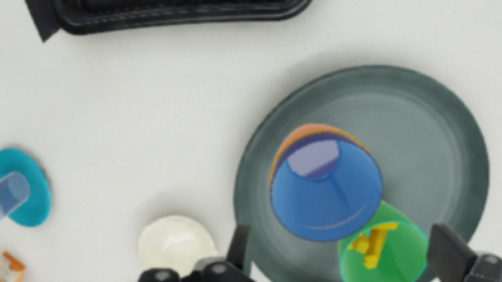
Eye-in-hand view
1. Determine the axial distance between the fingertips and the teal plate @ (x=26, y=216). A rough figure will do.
Roughly 6 inches
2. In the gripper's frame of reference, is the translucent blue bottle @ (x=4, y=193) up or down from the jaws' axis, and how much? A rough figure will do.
1 inch down
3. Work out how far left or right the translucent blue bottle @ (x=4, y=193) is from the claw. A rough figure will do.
13 inches left
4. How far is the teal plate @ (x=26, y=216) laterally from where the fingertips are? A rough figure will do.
13 inches left
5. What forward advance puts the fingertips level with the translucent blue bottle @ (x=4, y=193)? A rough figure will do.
Roughly 4 inches
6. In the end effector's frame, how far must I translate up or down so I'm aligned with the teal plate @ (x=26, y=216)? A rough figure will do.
3 inches down
